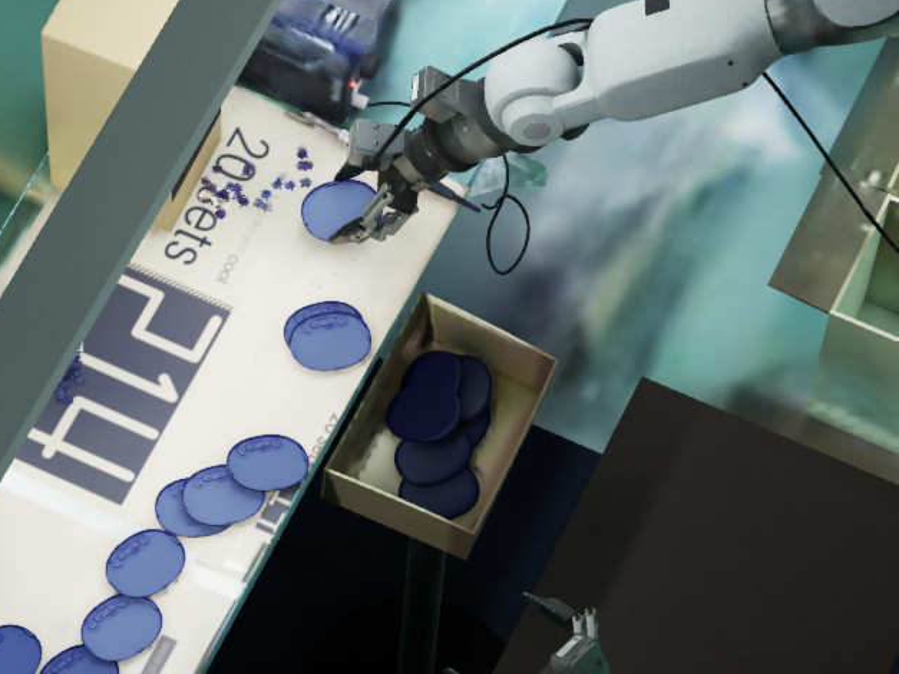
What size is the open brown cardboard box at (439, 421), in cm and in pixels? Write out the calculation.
Actual span ~ 23.4 cm
Edges: (388, 527), (488, 322)
Span in the image = sqrt((488 - 388)**2 + (527 - 322)**2) = 228 px
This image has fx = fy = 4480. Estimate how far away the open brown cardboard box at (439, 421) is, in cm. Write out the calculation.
Distance from the camera = focal length * actual span / span in the image = 4480 * 23.4 / 228 = 459.8 cm
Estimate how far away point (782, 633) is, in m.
4.625
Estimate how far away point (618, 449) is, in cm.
472.7
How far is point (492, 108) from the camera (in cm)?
426.9
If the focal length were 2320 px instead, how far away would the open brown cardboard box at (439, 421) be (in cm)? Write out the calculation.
Distance from the camera = focal length * actual span / span in the image = 2320 * 23.4 / 228 = 238.1 cm
